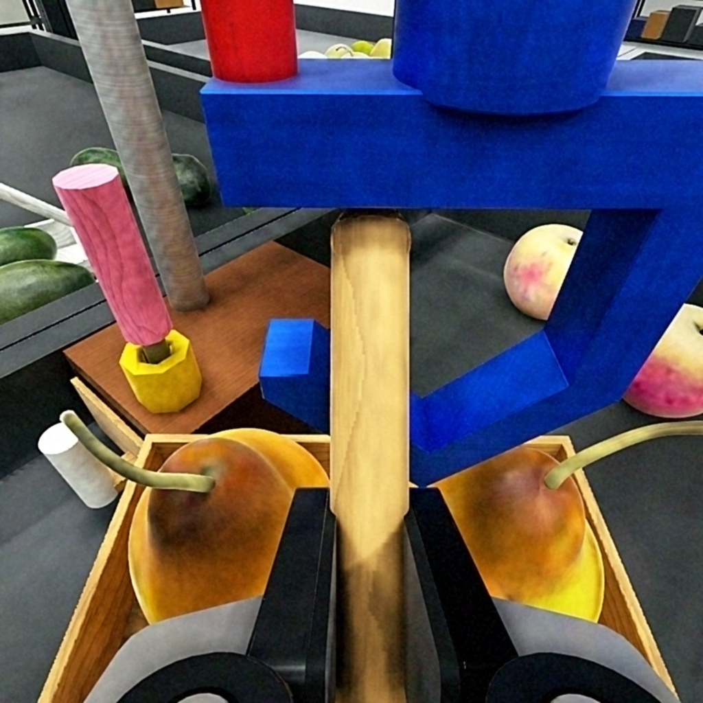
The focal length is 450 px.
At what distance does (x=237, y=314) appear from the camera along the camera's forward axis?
0.972 feet

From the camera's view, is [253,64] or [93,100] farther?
[93,100]

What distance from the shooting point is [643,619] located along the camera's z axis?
14.1cm

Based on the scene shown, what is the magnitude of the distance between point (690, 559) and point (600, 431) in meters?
0.093

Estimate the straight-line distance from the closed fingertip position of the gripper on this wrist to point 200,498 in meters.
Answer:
0.053

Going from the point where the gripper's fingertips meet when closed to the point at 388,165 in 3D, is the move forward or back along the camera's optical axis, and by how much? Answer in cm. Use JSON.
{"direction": "back", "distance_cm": 2.5}

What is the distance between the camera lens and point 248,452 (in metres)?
0.122

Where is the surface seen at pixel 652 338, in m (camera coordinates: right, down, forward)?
(0.044, -0.002, 0.065)

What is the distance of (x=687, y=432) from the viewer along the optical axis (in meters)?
0.103

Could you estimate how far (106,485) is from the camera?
0.852 ft

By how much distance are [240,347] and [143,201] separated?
9.6cm

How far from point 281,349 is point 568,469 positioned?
0.077 metres

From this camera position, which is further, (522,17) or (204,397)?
(204,397)

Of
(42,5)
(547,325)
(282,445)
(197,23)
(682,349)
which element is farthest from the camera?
(197,23)

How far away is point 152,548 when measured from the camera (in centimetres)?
11.8

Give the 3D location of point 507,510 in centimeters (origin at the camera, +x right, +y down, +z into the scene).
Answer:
(3.9, 3.9, 11.1)

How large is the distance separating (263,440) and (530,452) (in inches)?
3.39

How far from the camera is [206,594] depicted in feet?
0.392

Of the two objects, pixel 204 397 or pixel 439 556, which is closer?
pixel 439 556

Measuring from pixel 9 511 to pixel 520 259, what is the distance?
415 millimetres

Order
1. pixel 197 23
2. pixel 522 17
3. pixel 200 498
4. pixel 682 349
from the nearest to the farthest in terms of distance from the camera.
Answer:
pixel 522 17
pixel 200 498
pixel 682 349
pixel 197 23

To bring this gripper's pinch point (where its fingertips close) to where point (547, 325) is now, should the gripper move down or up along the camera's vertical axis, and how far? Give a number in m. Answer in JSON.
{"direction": "up", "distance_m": 0.036}

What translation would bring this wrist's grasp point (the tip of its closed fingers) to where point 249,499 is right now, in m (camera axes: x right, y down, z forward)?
(-0.028, 0.006, 0.041)

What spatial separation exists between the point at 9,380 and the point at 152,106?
18.2cm

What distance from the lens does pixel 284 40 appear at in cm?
4.3

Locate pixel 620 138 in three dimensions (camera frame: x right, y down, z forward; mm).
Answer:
(27, -22, 45)

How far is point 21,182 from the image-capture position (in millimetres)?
622
